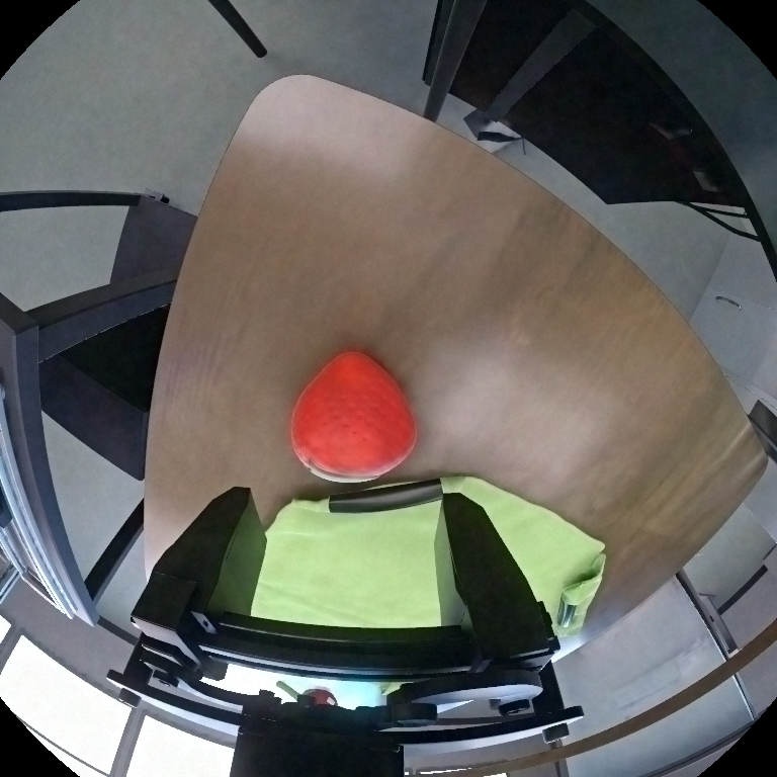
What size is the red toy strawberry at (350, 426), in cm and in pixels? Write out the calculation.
True span ≈ 4.2 cm
Opposite edges: (307, 470), (395, 382)
Apparent span = sqrt((395 - 307)^2 + (470 - 382)^2) = 124 px
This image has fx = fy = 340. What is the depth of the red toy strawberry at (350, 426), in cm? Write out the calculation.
Distance = focal length * true span / apparent span = 340 * 4.2 / 124 = 11.5 cm
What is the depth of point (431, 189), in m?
0.10
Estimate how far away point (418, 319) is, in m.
0.12
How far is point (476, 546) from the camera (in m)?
0.07
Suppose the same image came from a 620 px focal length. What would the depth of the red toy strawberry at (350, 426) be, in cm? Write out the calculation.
Distance = focal length * true span / apparent span = 620 * 4.2 / 124 = 21.0 cm
